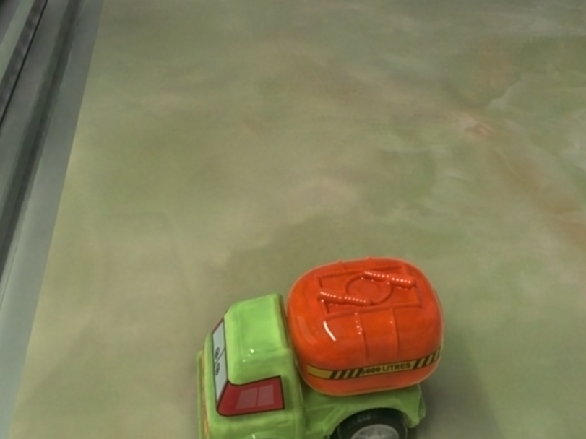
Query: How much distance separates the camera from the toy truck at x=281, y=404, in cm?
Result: The toy truck at x=281, y=404 lies at roughly 14.6 centimetres from the camera.
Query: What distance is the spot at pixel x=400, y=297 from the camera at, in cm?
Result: The spot at pixel x=400, y=297 has a depth from the camera of 14.4 centimetres.
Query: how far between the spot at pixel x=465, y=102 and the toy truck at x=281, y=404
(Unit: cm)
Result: The actual distance between the spot at pixel x=465, y=102 and the toy truck at x=281, y=404 is close to 17.1 centimetres.
